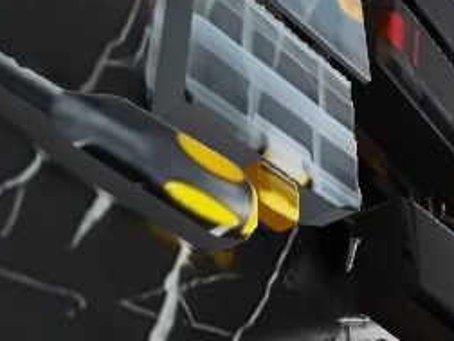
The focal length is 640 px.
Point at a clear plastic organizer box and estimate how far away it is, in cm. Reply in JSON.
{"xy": [280, 130], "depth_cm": 22.7}
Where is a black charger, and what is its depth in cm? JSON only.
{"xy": [420, 307], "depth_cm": 25.0}
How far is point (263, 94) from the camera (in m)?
0.23
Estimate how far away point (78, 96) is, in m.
0.17
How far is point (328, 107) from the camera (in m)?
0.26
